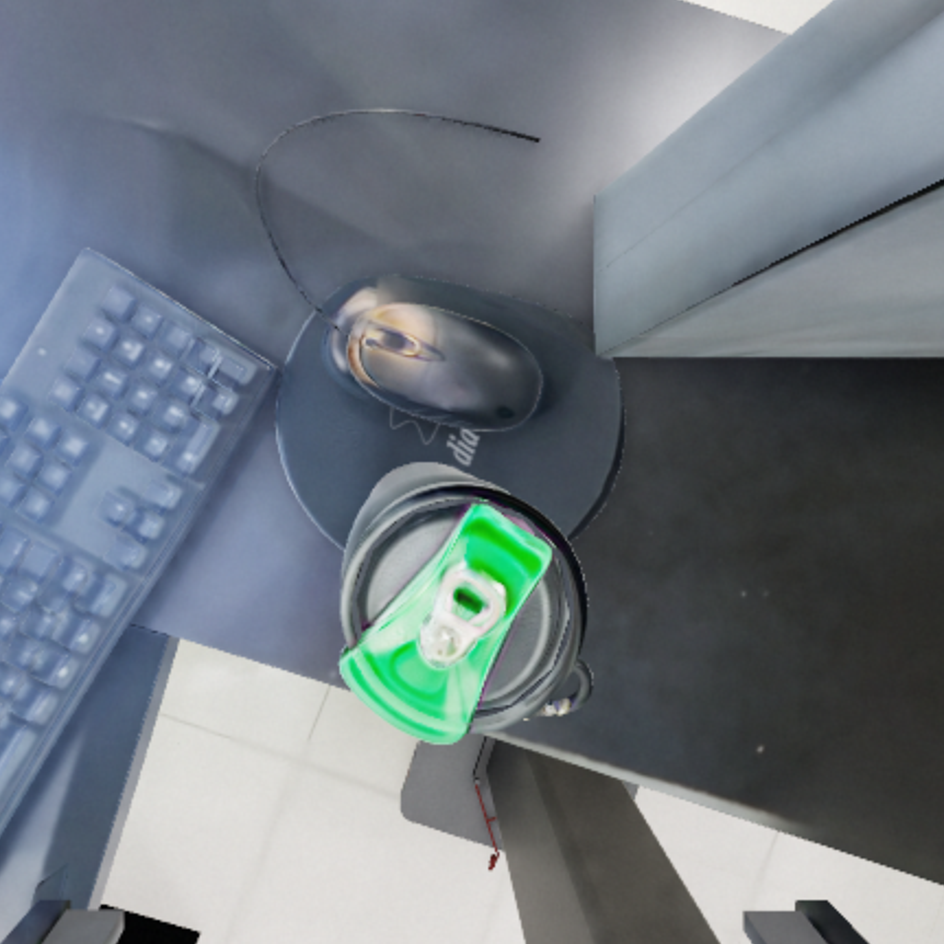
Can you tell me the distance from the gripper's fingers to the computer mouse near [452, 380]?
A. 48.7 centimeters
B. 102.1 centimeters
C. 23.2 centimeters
C
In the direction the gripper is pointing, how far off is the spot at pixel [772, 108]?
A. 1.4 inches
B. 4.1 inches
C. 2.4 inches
B
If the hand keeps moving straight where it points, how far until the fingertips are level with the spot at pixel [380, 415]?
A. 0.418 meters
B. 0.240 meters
B
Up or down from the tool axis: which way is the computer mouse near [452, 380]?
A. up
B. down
A
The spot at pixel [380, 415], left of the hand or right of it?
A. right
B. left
B
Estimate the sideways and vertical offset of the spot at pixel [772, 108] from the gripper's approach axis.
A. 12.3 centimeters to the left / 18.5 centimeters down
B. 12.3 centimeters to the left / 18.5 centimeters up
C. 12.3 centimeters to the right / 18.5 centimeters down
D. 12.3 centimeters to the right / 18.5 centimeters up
D
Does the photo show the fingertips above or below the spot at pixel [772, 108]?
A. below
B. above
A
